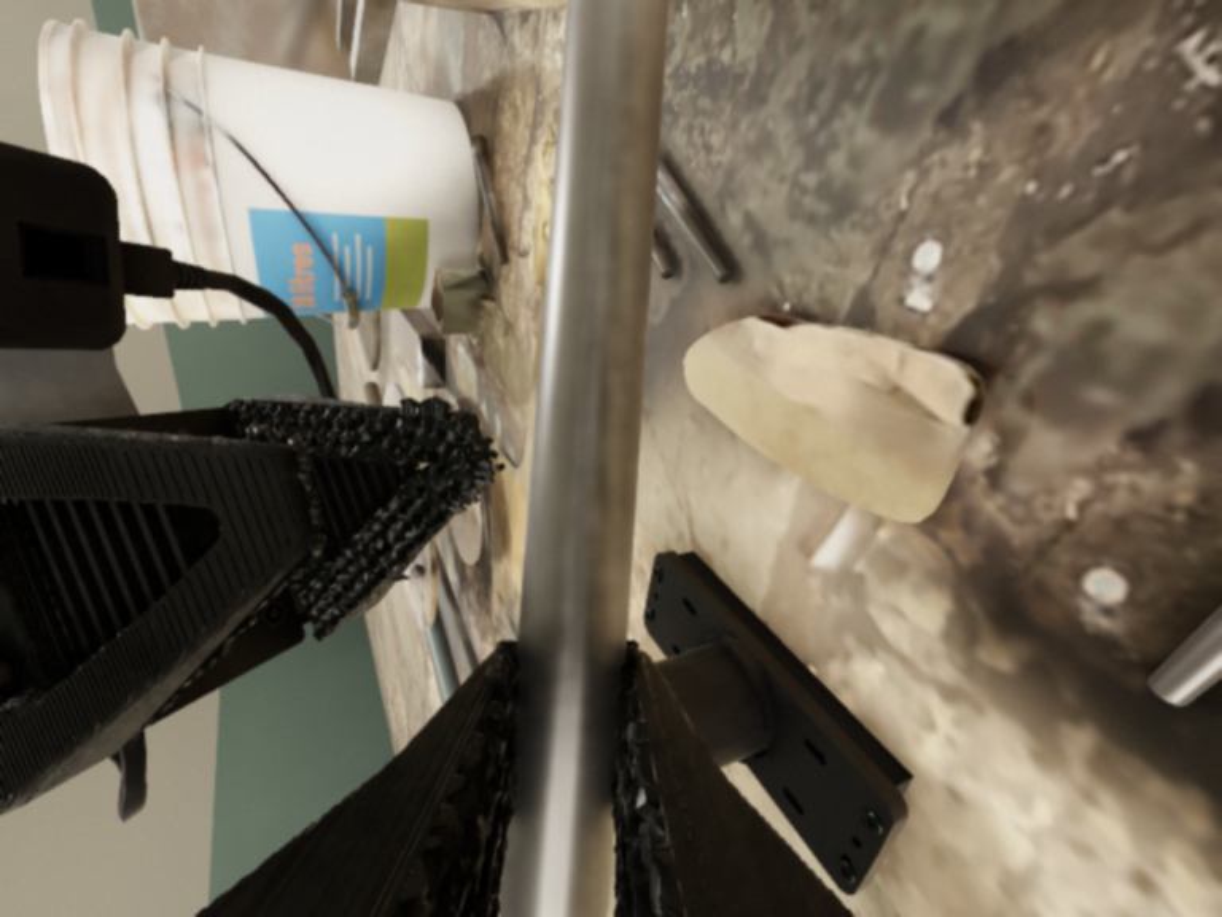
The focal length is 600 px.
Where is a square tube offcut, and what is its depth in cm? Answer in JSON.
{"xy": [460, 293], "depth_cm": 70.4}
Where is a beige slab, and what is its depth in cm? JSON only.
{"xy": [801, 390], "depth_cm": 28.0}
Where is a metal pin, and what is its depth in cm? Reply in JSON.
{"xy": [702, 238], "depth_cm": 34.9}
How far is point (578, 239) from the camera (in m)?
0.07
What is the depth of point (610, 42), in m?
0.06
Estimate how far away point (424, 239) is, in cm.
72.6
